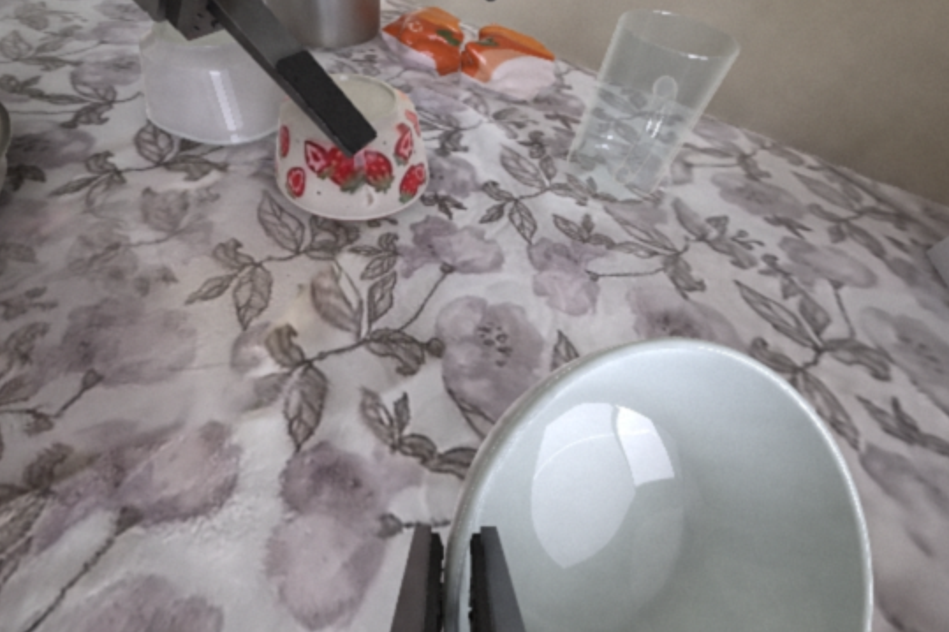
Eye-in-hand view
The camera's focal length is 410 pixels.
The gripper's vertical error to the clear cup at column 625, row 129, expressed in its own frame, is 18.3 cm up.
In the left-right direction, the clear cup is displaced from the claw by 12.4 cm right.
Moving straight along its axis, the tool tip reaches the level of the clear cup after 19.3 cm.
